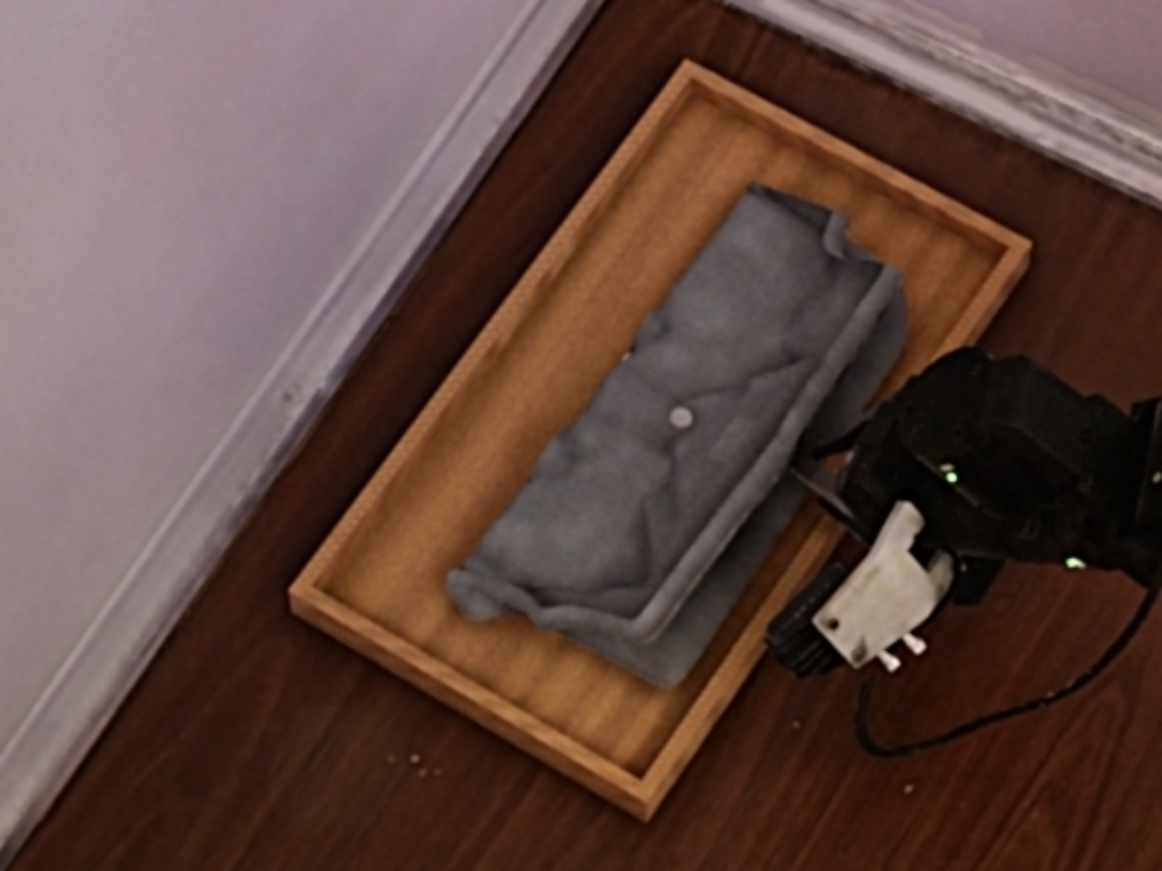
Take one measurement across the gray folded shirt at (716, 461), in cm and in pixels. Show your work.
Actual span ~ 11.8 cm
Opposite edges: (605, 377), (789, 517)
Span in the image = sqrt((789 - 605)**2 + (517 - 377)**2) = 231 px
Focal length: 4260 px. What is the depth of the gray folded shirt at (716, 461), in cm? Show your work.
Depth = focal length * actual span / span in the image = 4260 * 11.8 / 231 = 217.6 cm
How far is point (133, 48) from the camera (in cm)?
186.0
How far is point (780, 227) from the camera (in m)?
2.20
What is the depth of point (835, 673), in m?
2.11
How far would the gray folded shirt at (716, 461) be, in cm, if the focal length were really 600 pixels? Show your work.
Depth = focal length * actual span / span in the image = 600 * 11.8 / 231 = 30.6 cm
